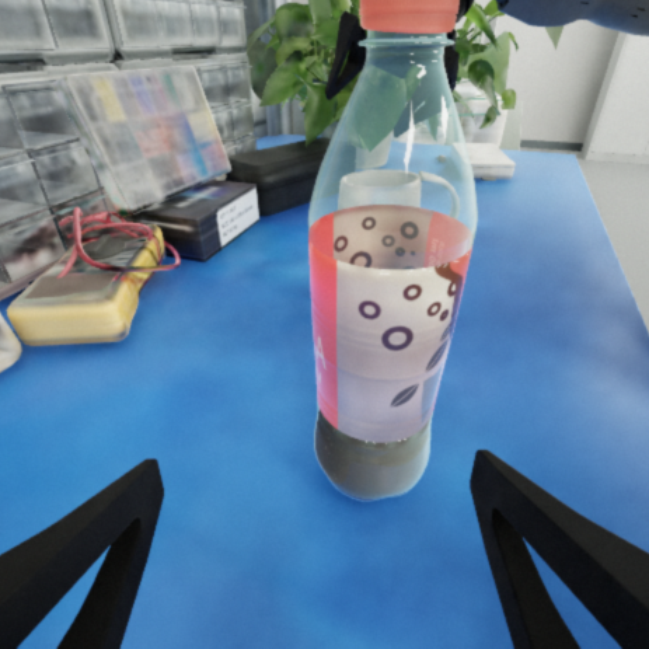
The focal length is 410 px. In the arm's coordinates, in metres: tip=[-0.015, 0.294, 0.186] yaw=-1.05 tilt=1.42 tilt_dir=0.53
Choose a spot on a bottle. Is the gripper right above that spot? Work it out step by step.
Bottle: at (390, 138)
Going straight down, the gripper lands at: (320, 625)
Gap right in the image: about 0.023 m
Gap up in the image: about 0.060 m
Image right, in the arm's axes = (cos(yaw), sin(yaw)) = (cos(-1.05), sin(-1.05)) = (0.498, -0.867)
Image up, in the arm's axes = (-sin(yaw), cos(yaw)) = (0.867, 0.498)
Move = gap right * image right + gap up * image up = 0.023 * (0.498, -0.867) + 0.060 * (0.867, 0.498) = (0.063, 0.010) m
New position = tip + move = (-0.015, 0.294) + (0.063, 0.010) = (0.048, 0.304) m
Length of the move = sqrt(0.063^2 + 0.010^2) = 0.064 m
Lined up (within 0.02 m)? 0.064 >= 0.02, so no
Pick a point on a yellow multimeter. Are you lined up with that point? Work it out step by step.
Yellow multimeter: at (77, 295)
Going straight down, the gripper lands at: (320, 625)
Gap right in the image: about -0.195 m
Gap up in the image: about 0.207 m
Image right, in the arm's axes = (cos(yaw), sin(yaw)) = (cos(-1.05), sin(-1.05)) = (0.498, -0.867)
Image up, in the arm's axes = (-sin(yaw), cos(yaw)) = (0.867, 0.498)
Move = gap right * image right + gap up * image up = -0.195 * (0.498, -0.867) + 0.207 * (0.867, 0.498) = (0.082, 0.272) m
New position = tip + move = (-0.015, 0.294) + (0.082, 0.272) = (0.067, 0.566) m
Length of the move = sqrt(0.082^2 + 0.272^2) = 0.284 m
Lined up (within 0.02 m)? 0.284 >= 0.02, so no
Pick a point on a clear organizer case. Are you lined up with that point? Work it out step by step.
Clear organizer case: at (128, 140)
Going straight down, the gripper lands at: (320, 625)
Gap right in the image: about -0.203 m
Gap up in the image: about 0.385 m
Image right, in the arm's axes = (cos(yaw), sin(yaw)) = (cos(-1.05), sin(-1.05)) = (0.498, -0.867)
Image up, in the arm's axes = (-sin(yaw), cos(yaw)) = (0.867, 0.498)
Move = gap right * image right + gap up * image up = -0.203 * (0.498, -0.867) + 0.385 * (0.867, 0.498) = (0.233, 0.368) m
New position = tip + move = (-0.015, 0.294) + (0.233, 0.368) = (0.218, 0.662) m
Length of the move = sqrt(0.233^2 + 0.368^2) = 0.436 m
Lined up (within 0.02 m)? 0.436 >= 0.02, so no
